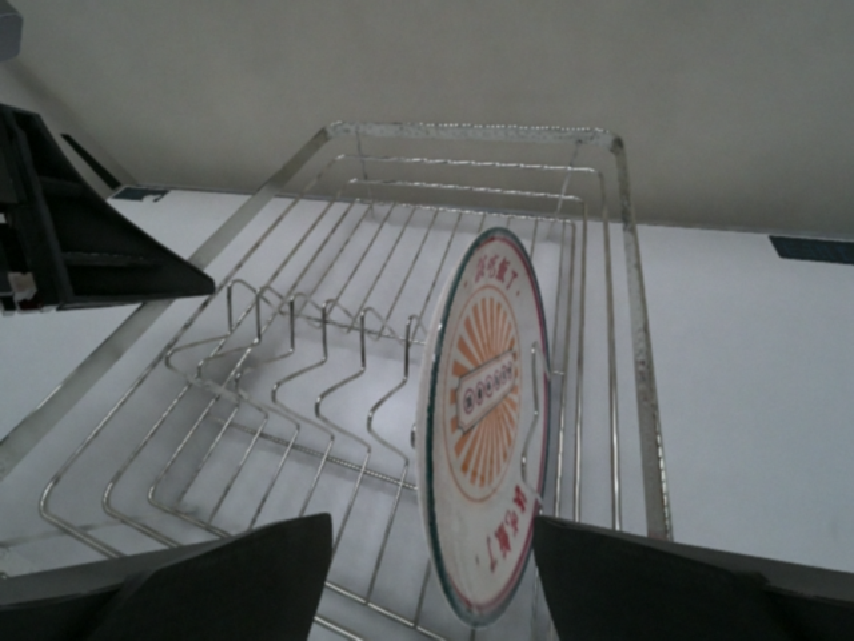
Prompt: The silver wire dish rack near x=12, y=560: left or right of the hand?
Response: Left, no doubt.

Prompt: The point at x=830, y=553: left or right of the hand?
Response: Right, no doubt.

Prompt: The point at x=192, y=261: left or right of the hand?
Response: Left, no doubt.

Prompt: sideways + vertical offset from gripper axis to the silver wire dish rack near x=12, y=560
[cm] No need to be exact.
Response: Go 18 centimeters left and 7 centimeters down.

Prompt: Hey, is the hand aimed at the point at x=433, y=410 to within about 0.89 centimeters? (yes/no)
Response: no

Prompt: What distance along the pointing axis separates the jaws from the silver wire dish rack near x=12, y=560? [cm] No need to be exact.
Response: 3 centimeters more.

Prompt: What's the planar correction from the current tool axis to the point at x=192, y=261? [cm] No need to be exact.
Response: Move the gripper 18 centimeters left and 6 centimeters up.

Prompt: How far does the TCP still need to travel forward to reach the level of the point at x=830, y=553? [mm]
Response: Approximately 75 millimeters.

